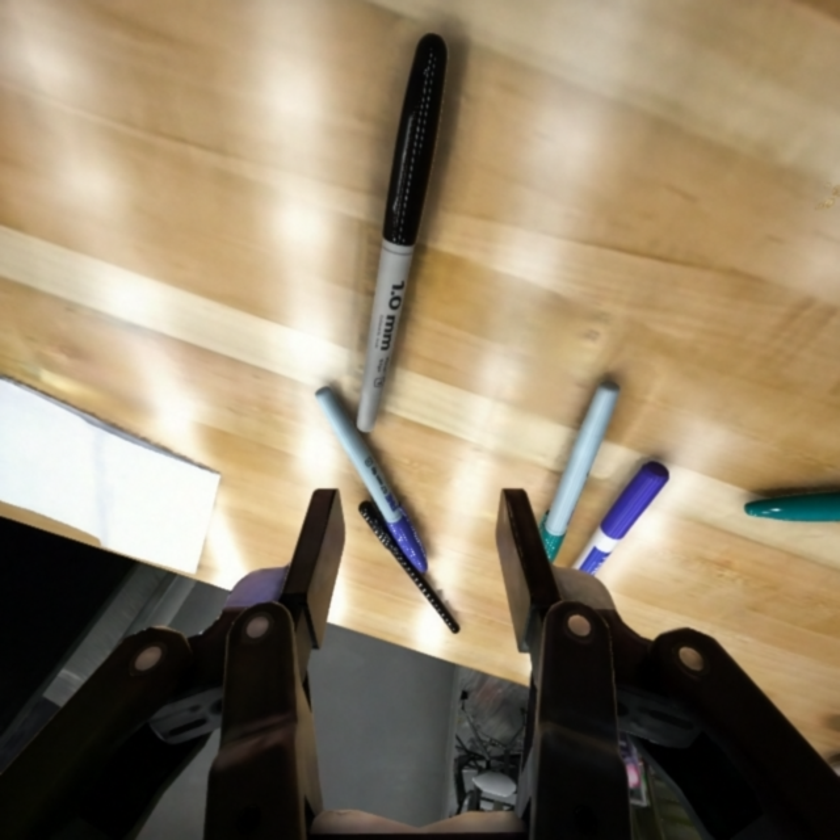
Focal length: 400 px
### Left or right of the claw is the pen at (372, 470)?
(1) right (2) left
2

### what's the side-to-side gap from the fingers to the white paper at (97, 474)
(1) right: 21.2cm (2) left: 21.2cm
2

### What lateral offset separates the marker at (397, 267) from the gripper's fingertips (centimeters)?
Left: 0.8cm.

### Under 3cm from my fingertips to point (414, 376)?
(1) No (2) Yes
1

